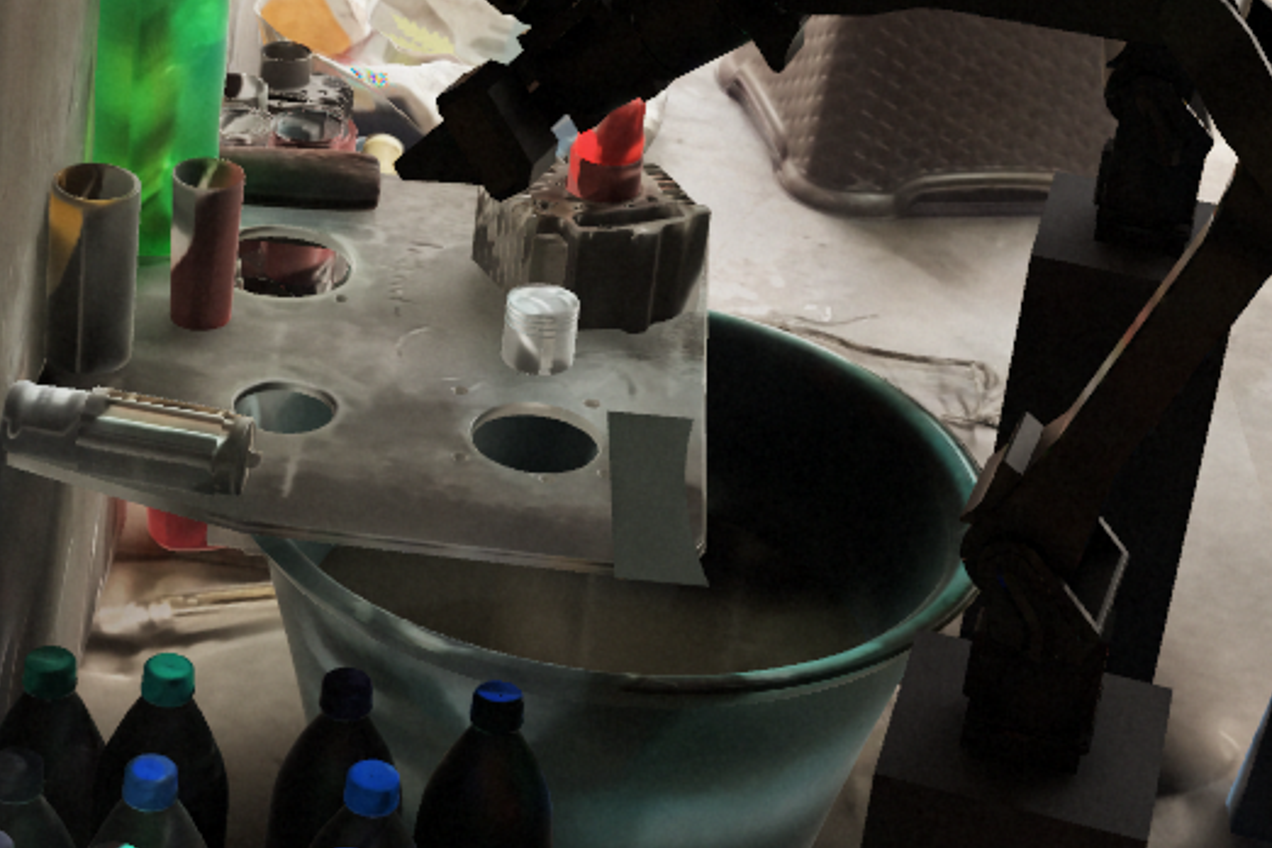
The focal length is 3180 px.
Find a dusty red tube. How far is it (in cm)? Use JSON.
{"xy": [201, 283], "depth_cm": 196.4}
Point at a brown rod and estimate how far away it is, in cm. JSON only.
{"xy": [269, 179], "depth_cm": 212.4}
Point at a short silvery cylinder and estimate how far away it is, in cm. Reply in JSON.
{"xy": [551, 339], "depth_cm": 195.2}
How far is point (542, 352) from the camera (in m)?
1.955
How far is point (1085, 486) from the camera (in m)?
1.584
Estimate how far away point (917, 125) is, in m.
2.985
